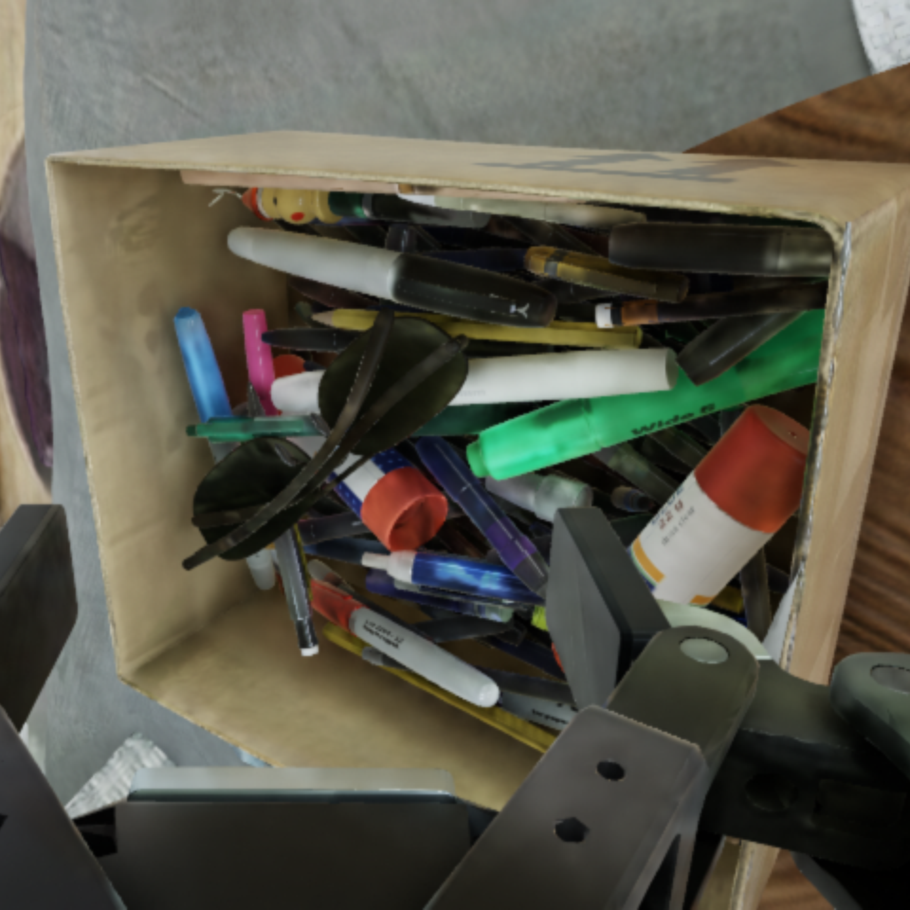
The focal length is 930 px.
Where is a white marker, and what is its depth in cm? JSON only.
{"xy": [531, 382], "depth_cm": 27.6}
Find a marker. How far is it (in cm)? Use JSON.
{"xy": [306, 256], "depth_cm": 31.6}
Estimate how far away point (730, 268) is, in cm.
22.8
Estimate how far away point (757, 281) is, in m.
0.237
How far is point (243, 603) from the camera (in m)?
0.412
